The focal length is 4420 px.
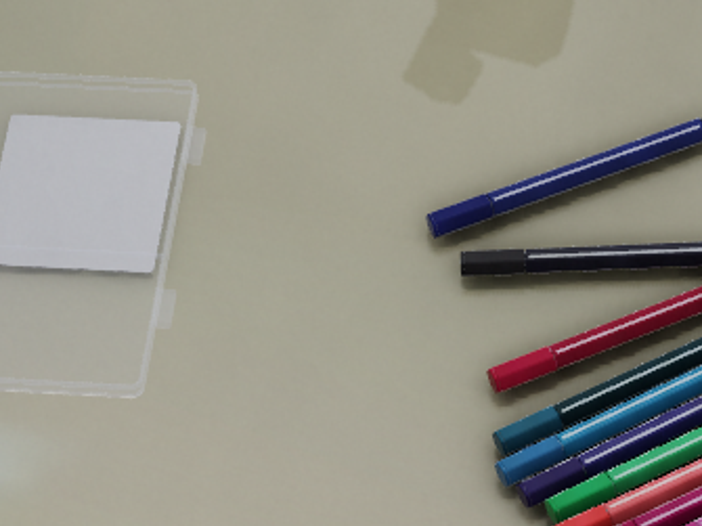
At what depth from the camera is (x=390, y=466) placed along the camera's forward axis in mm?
1763

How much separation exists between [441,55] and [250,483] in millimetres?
232

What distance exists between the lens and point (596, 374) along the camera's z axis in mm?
1783

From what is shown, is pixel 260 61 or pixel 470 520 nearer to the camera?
pixel 470 520

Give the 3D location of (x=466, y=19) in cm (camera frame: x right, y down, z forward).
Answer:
(5.0, -10.5, 190.3)

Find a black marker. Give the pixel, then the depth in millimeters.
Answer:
(684,250), 1804 millimeters

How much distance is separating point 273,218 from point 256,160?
0.033m

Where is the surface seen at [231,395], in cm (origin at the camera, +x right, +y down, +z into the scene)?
(-4.8, 5.3, 179.0)

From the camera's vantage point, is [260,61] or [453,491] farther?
[260,61]

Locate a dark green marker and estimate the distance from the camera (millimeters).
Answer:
(659, 369), 1768 millimeters

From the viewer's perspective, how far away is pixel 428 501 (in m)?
1.751

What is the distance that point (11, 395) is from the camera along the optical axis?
1799 mm

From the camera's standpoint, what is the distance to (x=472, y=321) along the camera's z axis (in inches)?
71.00

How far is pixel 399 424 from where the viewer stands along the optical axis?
1.775 meters

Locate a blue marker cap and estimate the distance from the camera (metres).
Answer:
(451, 223), 1.824 metres

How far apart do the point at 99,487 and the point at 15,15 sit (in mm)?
256

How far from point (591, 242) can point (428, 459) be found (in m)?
0.126

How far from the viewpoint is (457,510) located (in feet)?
5.732

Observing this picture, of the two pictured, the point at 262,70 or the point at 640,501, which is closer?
the point at 640,501

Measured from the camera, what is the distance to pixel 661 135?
6.045 feet
